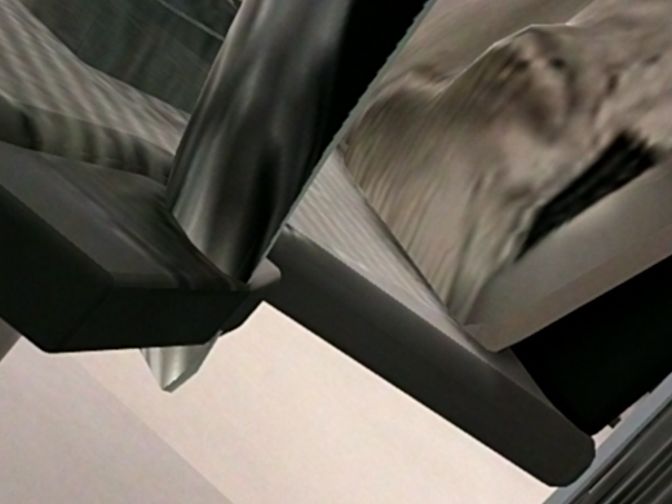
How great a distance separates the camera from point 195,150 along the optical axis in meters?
0.32

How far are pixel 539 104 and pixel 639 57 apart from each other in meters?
0.03

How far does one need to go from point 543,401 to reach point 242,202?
0.17 meters

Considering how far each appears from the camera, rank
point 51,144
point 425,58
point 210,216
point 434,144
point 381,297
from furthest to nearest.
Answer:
1. point 425,58
2. point 434,144
3. point 381,297
4. point 210,216
5. point 51,144

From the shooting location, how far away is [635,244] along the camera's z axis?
0.42 meters

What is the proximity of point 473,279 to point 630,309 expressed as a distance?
0.05m

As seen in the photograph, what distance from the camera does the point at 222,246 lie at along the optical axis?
31.8 cm

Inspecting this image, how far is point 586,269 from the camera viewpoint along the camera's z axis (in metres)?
0.43

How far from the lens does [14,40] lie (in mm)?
331

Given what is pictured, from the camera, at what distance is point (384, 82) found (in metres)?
0.57

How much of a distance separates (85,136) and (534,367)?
208mm

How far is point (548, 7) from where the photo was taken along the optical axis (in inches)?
20.08

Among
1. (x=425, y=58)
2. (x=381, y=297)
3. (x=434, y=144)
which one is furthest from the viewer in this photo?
(x=425, y=58)

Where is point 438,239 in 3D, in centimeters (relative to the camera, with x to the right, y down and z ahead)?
(3.4, -0.4, 47.2)

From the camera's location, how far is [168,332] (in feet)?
1.00

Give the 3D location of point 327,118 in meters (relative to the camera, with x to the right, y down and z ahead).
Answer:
(-0.002, -0.029, 0.308)

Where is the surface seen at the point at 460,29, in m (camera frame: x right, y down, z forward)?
(0.047, -0.083, 0.537)

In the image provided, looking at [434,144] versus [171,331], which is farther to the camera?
[434,144]

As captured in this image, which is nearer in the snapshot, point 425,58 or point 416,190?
point 416,190

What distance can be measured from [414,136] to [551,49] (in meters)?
0.07

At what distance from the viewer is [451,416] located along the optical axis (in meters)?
0.43

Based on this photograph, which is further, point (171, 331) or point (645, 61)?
point (645, 61)

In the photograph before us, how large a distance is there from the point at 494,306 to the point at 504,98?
0.07 meters
